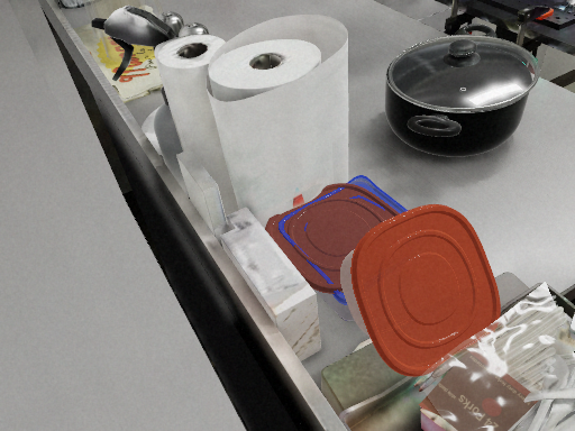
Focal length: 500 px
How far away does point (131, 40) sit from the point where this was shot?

70.0 cm

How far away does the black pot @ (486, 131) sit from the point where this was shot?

81.2 cm

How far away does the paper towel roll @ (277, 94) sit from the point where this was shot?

56.1 cm

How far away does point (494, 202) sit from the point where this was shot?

78.6 cm

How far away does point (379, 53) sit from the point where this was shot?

117.0 cm

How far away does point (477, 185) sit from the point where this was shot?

81.7 cm

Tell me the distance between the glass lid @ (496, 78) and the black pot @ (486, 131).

8.7 cm

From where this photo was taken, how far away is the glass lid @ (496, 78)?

80.4 cm

